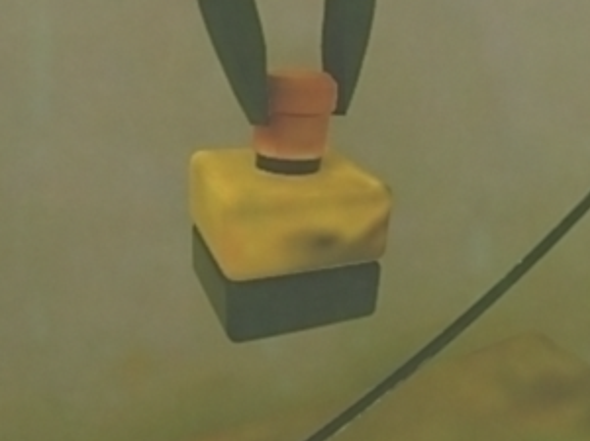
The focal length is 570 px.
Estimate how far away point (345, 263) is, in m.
0.236
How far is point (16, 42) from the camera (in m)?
0.337
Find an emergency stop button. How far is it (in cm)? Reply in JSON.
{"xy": [275, 238], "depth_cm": 21.7}
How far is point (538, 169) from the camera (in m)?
0.573
